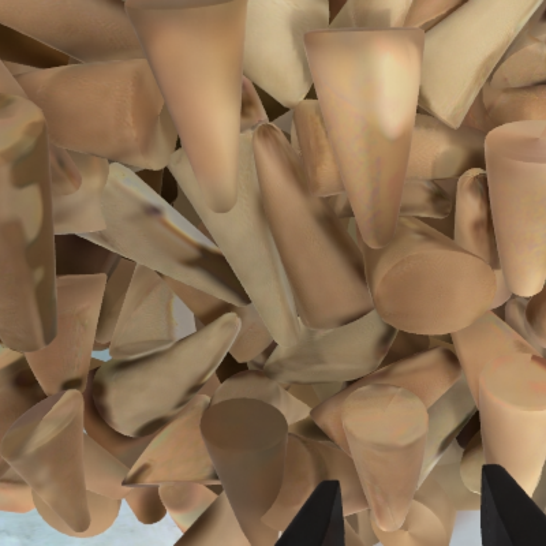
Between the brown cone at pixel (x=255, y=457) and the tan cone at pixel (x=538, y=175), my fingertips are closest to the brown cone.
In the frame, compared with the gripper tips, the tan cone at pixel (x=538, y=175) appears higher.
